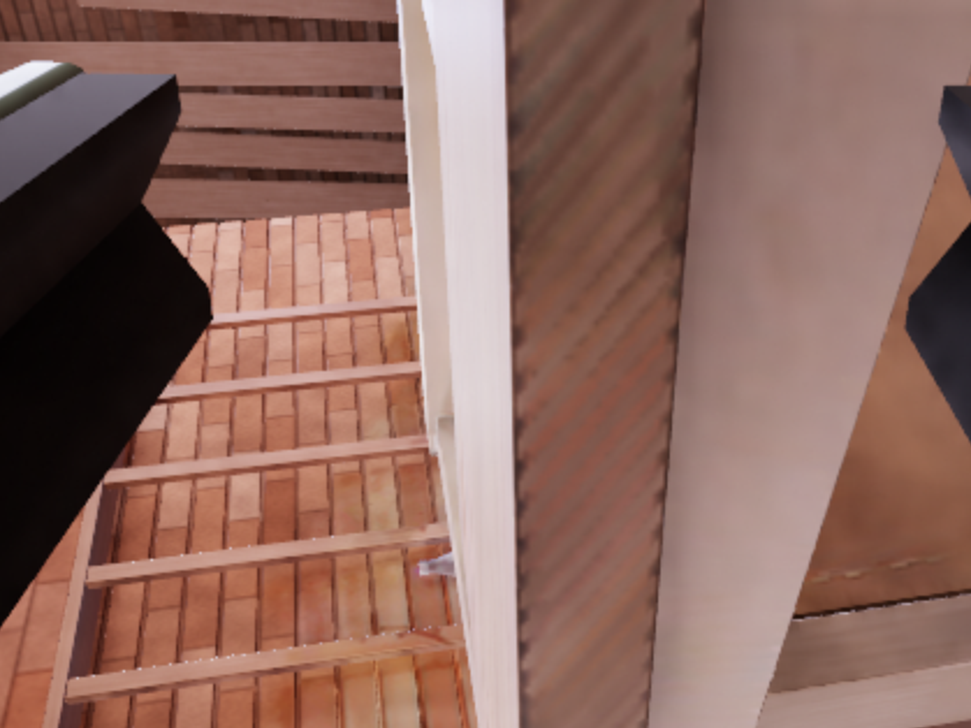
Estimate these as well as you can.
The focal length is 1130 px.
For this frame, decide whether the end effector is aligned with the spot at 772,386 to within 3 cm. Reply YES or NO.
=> NO.
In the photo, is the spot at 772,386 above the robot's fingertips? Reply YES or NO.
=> NO.
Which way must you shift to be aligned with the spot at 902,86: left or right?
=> Right.
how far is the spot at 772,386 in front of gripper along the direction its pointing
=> 7.0 cm.
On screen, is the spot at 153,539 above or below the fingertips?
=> Below.
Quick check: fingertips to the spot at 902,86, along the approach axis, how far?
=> 5.5 cm.
